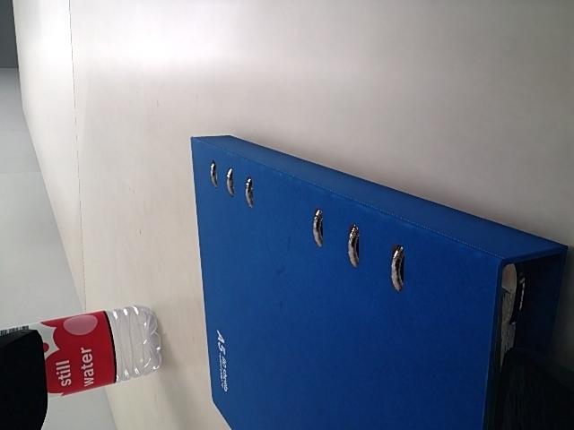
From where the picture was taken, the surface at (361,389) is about 0.16m away.
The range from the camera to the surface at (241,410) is 0.27m.
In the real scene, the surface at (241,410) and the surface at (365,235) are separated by 0.16m, point to point.
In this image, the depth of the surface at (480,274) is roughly 0.11m.
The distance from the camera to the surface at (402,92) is 0.16m.
